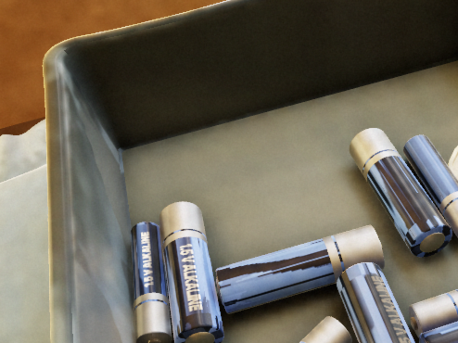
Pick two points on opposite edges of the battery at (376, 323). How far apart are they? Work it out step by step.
True size ~ 1.4 cm
Opposite edges: (355, 334), (401, 313)
Apparent size = sqrt((401 - 355)**2 + (334 - 313)**2) = 51 px
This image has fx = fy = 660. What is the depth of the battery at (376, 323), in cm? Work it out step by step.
Depth = focal length * true size / apparent size = 660 * 1.4 / 51 = 18.1 cm
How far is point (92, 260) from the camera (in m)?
0.178
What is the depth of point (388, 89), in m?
0.265
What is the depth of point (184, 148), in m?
0.255
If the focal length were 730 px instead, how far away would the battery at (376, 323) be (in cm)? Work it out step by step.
Depth = focal length * true size / apparent size = 730 * 1.4 / 51 = 20.0 cm
